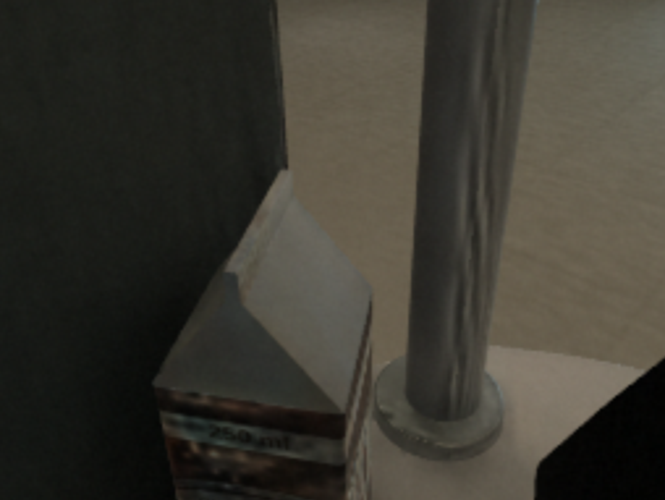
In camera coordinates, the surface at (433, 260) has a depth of 7.0 inches.
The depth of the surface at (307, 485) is 5.4 inches.
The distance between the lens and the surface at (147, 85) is 5.3 inches.
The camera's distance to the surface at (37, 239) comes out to 5.1 inches.
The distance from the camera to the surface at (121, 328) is 6.1 inches.
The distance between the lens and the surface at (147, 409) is 6.7 inches.
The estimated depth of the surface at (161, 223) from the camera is 5.9 inches.
